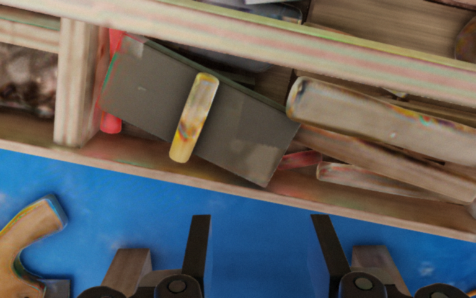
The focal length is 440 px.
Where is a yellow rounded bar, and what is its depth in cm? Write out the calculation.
Location: (206, 94)
Endpoints: (176, 162), (209, 73)
Size in the image = √((209 - 176)² + (162 - 73)²) = 95 px
Physical size ≈ 7.2 cm
Distance = focal length × physical size / size in the image = 440 × 7.2 / 95 = 33.3 cm
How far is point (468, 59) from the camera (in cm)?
34.0
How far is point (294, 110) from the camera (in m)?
0.312
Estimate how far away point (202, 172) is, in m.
0.364
